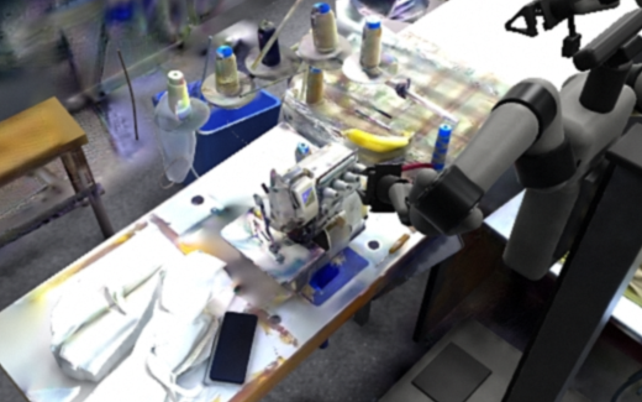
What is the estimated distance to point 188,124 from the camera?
1.60 metres

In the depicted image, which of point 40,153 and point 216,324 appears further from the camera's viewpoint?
point 40,153

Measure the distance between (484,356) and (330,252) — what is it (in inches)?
31.28

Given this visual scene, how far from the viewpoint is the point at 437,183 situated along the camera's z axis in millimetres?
1022

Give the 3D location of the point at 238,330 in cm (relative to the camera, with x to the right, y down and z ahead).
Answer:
(-17.7, 27.9, 148.8)

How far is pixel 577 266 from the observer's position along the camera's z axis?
1.45m

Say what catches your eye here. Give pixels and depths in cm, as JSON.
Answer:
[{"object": "translucent curved sheet", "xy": [180, 156], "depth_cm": 161.1}, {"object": "beige thread cone", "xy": [225, 61], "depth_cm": 161.9}]

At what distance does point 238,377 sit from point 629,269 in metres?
0.78

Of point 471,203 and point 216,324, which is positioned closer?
point 471,203

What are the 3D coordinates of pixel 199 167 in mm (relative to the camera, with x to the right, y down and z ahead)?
(-476, -130, 2711)

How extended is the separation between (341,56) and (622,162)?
0.74 meters

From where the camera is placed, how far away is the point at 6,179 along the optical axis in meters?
2.29

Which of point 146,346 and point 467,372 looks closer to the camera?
point 146,346

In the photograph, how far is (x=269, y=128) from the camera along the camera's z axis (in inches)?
108.86

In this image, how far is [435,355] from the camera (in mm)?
2148

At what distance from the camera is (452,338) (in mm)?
2194

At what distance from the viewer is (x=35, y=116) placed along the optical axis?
8.039 feet

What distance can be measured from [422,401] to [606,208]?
0.94m
